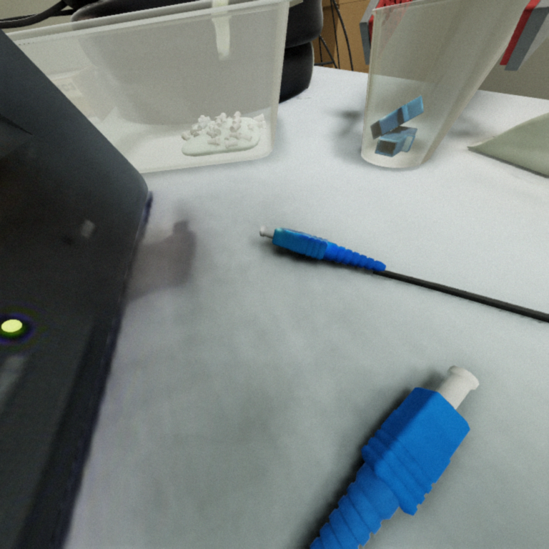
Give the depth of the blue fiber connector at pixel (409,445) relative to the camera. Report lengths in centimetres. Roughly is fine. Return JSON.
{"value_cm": 4}
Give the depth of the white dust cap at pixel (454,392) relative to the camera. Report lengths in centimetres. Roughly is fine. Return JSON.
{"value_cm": 5}
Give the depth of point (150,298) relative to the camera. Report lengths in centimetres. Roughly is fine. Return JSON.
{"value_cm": 8}
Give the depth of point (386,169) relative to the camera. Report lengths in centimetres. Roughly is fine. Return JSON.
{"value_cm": 12}
